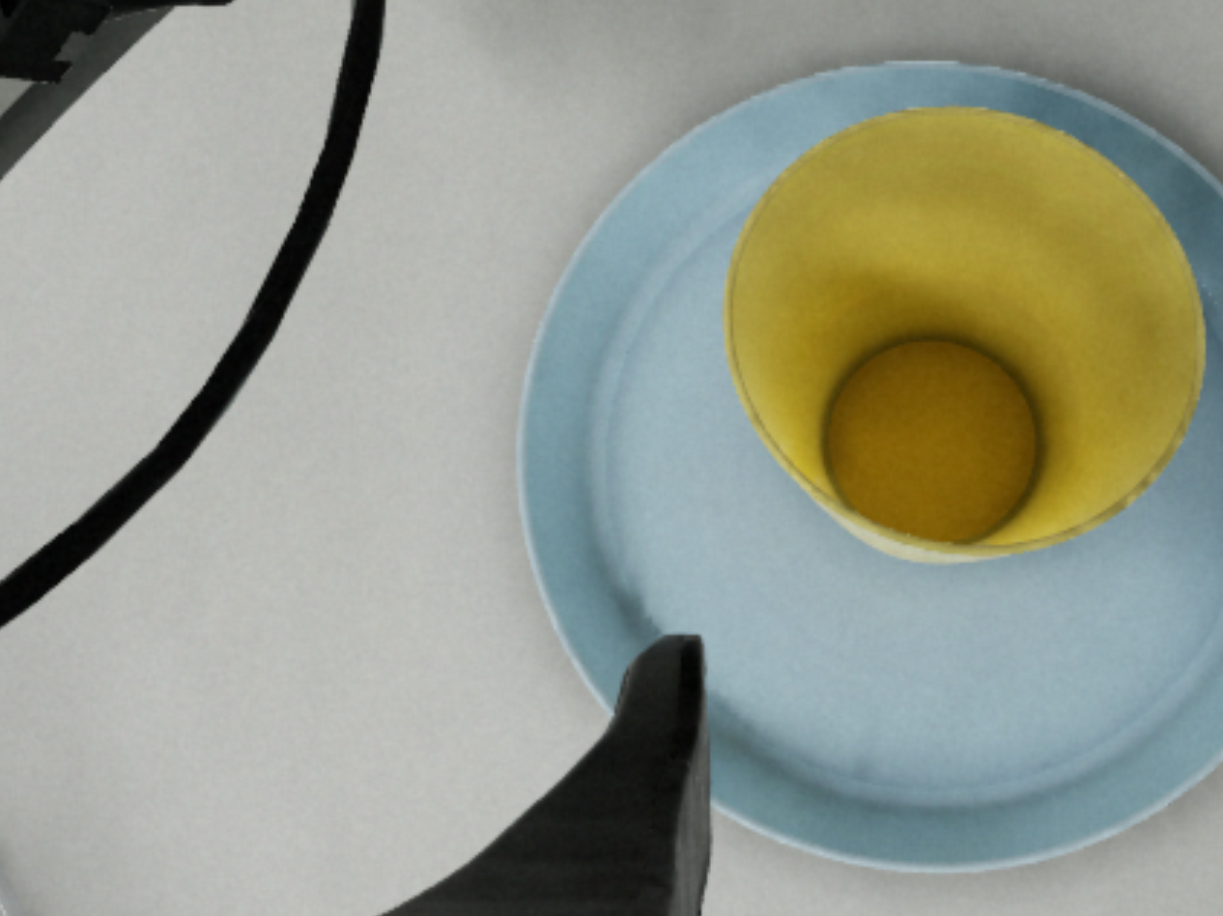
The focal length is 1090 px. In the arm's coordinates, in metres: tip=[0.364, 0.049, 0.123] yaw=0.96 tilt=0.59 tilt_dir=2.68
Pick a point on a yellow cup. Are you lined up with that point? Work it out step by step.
Yellow cup: at (891, 369)
Spot straight below the gripper: (996, 690)
Offset right in the picture ≈ -0.019 m
Offset up in the picture ≈ 0.074 m
Picture right, in the arm's axes = (cos(yaw), sin(yaw)) = (cos(0.96), sin(0.96)) = (0.574, 0.819)
Picture up, in the arm's axes = (-sin(yaw), cos(yaw)) = (-0.819, 0.574)
Move = offset right · picture right + offset up · picture up = -0.019 · (0.574, 0.819) + 0.074 · (-0.819, 0.574) = (-0.072, 0.027) m
Goal = tip + move = (0.364, 0.049) + (-0.072, 0.027) = (0.292, 0.076) m
Distance to move = √((-0.072)² + 0.027²) = 0.077 m
Lined up (within 0.02 m)? 0.077 ≥ 0.02, so no
